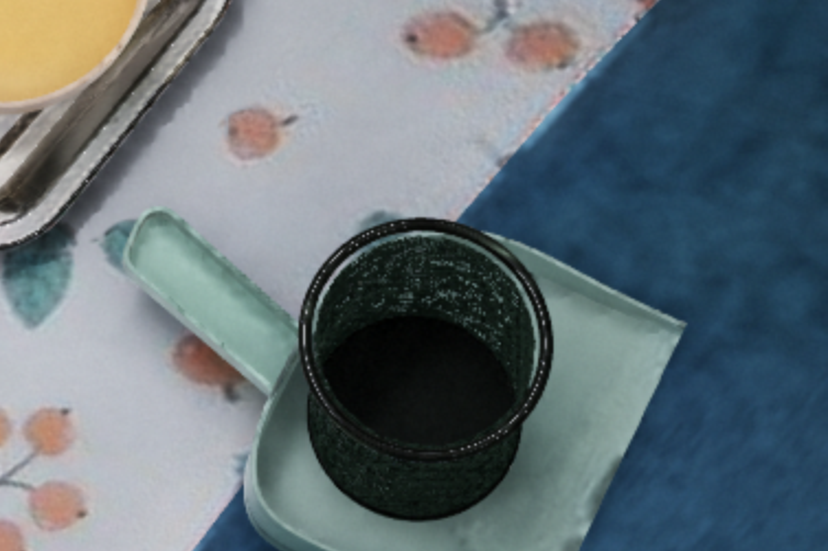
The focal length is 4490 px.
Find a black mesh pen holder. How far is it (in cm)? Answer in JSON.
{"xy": [400, 409], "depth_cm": 173.5}
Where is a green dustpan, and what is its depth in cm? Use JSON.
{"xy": [284, 490], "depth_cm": 172.8}
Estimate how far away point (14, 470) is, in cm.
173.1
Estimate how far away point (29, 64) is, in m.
1.74
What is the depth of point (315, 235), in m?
1.76
